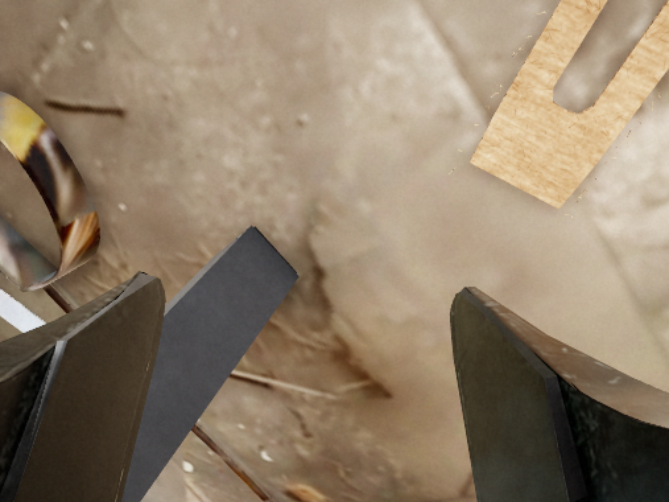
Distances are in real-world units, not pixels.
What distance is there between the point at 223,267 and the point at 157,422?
9.5 centimetres

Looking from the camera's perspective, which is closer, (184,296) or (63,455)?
(63,455)

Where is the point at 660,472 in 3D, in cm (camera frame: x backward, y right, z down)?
(-6.4, 3.9, 2.6)

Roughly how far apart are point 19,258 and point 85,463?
1.148 ft

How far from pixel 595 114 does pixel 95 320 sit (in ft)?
0.71

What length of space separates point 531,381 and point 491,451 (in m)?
0.03

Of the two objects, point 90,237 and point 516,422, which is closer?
point 516,422

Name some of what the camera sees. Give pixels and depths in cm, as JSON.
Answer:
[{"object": "white strip", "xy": [11, 307], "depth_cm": 45.8}]

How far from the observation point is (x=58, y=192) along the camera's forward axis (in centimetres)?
34.7

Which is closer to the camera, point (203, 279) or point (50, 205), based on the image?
point (203, 279)

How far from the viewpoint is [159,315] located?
145mm

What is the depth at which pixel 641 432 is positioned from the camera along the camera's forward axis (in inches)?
2.67

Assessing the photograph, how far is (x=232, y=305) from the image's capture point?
0.29 metres

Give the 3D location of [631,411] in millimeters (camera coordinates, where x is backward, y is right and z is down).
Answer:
(-73, 40, 22)

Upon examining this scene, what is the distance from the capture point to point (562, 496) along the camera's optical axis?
83 mm

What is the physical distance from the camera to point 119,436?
118 mm

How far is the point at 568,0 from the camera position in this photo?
225 millimetres

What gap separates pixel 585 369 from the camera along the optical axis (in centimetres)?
9.2
